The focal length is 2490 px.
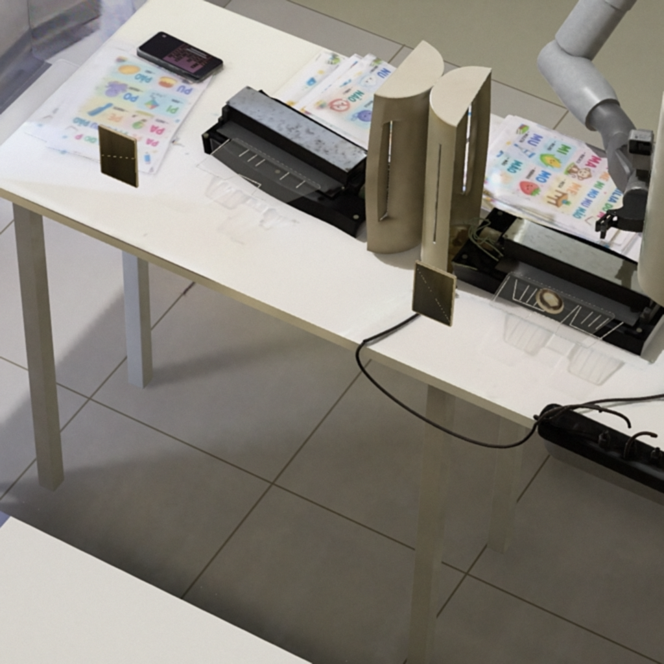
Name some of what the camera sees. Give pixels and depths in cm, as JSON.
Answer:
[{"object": "printed card", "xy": [305, 75], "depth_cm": 477.0}, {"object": "clear plastic paper tray", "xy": [570, 319], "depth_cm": 425.3}, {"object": "beige cover", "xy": [441, 181], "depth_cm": 423.0}]

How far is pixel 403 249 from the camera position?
4446mm

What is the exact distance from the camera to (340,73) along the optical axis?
187.75 inches

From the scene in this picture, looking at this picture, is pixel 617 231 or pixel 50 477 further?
pixel 50 477

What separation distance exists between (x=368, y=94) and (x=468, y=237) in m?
0.413

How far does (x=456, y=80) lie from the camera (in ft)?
13.801

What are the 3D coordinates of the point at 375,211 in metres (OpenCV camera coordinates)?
(0.075, -0.211, 4.356)

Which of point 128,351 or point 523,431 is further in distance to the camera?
point 128,351

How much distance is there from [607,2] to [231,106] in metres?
0.708

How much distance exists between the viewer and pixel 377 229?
4396 millimetres

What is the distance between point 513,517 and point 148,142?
110.3cm

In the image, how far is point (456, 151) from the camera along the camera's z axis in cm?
436.4

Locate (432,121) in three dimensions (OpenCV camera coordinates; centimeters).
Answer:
(16.8, -35.2, 417.5)

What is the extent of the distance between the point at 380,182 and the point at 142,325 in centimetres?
110.2

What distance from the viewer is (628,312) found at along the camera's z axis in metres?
4.284

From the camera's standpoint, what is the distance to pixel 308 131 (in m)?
4.524

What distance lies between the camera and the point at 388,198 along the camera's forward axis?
4.357 metres

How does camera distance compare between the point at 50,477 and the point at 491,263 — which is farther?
the point at 50,477
